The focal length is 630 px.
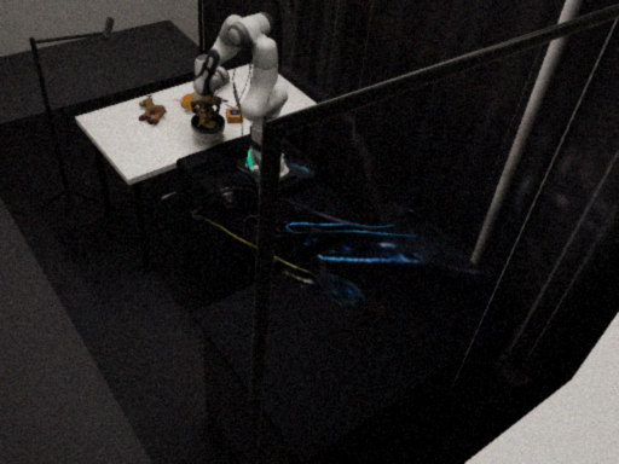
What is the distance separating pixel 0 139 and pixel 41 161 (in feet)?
1.273

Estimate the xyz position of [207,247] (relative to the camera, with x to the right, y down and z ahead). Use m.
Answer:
(-0.512, 0.076, 3.151)

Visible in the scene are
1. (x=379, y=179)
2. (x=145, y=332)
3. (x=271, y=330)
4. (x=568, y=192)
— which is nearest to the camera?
(x=271, y=330)

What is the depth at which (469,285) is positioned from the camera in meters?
2.740

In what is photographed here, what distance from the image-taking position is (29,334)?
3.193 metres

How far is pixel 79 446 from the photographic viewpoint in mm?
2798

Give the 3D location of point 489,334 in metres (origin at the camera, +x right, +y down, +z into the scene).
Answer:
(0.730, 0.416, 2.558)

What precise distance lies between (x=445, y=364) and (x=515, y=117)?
1112 mm

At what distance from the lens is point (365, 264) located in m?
2.775

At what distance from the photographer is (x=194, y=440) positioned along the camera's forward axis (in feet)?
9.404

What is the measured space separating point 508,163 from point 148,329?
1.962m

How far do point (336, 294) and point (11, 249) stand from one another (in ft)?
6.744

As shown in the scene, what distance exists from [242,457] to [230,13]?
9.818ft

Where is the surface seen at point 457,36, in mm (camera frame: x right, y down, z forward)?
(663, -873, 2814)

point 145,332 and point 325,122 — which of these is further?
point 325,122

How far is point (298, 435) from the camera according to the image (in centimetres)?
216.4

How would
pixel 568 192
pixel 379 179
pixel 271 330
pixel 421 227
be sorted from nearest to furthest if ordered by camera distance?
1. pixel 271 330
2. pixel 568 192
3. pixel 421 227
4. pixel 379 179

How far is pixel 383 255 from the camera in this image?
2823 millimetres

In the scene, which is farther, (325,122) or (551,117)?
(325,122)

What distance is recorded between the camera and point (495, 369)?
10.830 ft

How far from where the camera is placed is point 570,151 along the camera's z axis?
101.59 inches

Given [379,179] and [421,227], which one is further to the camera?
[379,179]

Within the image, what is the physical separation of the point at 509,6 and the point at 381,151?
3.841 feet
